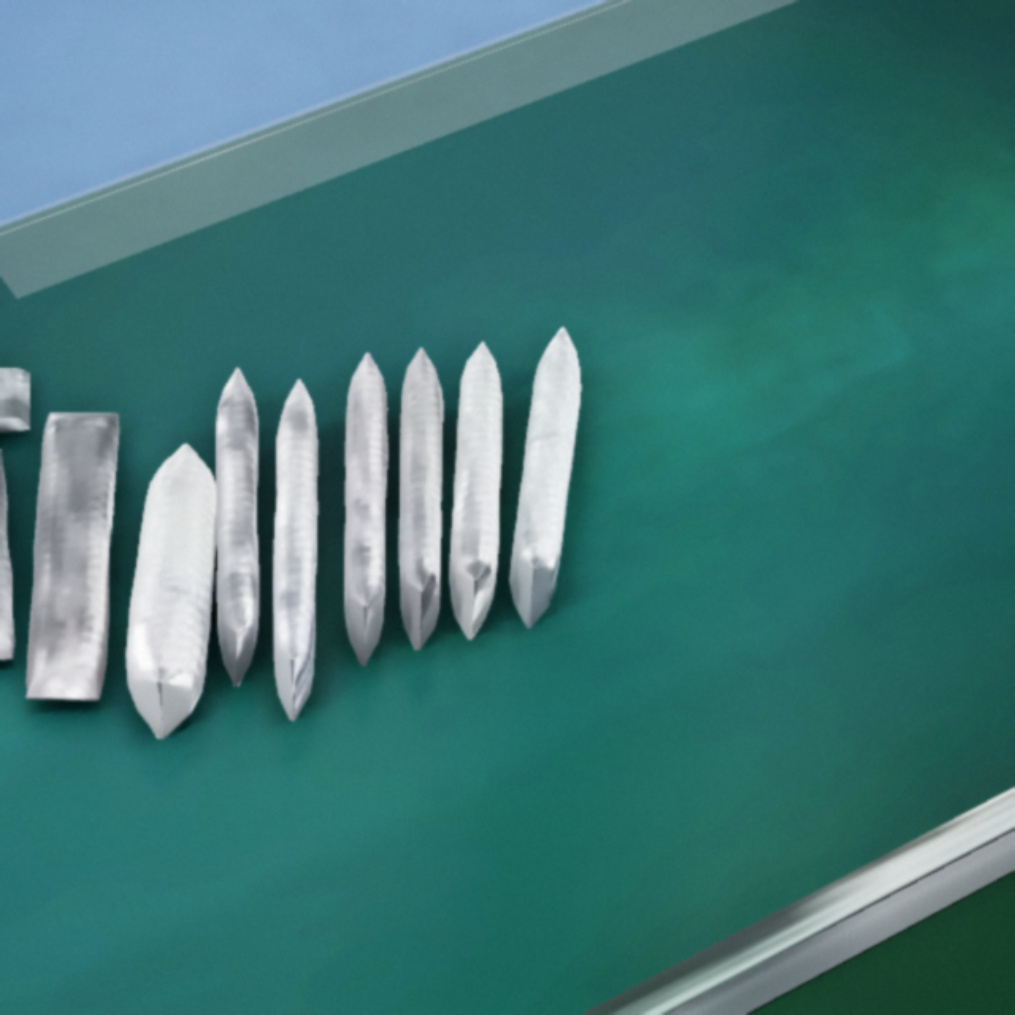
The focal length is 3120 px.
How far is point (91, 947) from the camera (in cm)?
77.7
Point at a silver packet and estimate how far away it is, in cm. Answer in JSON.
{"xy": [298, 608], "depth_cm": 81.8}
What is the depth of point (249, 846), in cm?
80.0
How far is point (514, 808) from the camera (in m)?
0.812
